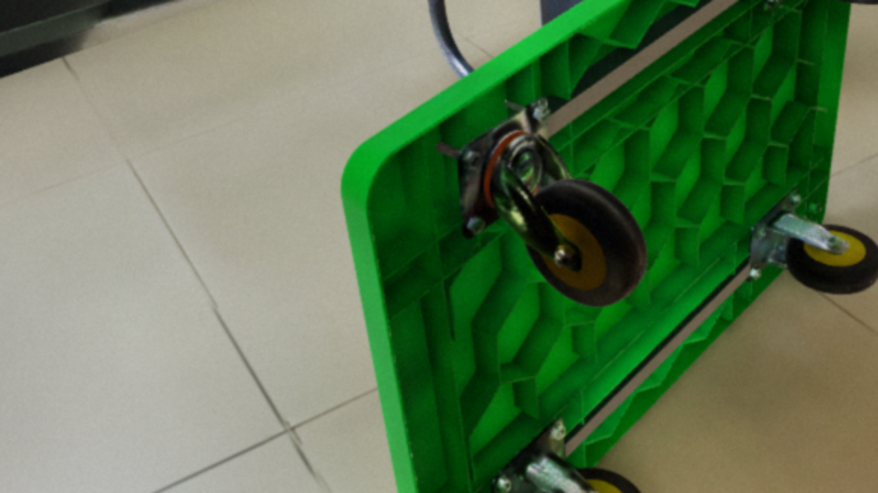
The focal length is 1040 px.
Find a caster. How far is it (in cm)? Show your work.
Location: (578, 217)
Endpoints: (479, 135), (607, 305)
Apparent size = sqrt((607 - 479)^2 + (305 - 135)^2) = 213 px
True size ≈ 14.7 cm
Distance from the camera = focal length * true size / apparent size = 1040 * 14.7 / 213 = 71.8 cm
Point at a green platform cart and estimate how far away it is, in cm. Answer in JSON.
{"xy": [648, 119], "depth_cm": 87.9}
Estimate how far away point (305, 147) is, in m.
1.532
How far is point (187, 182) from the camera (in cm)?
149.2
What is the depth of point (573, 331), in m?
0.958
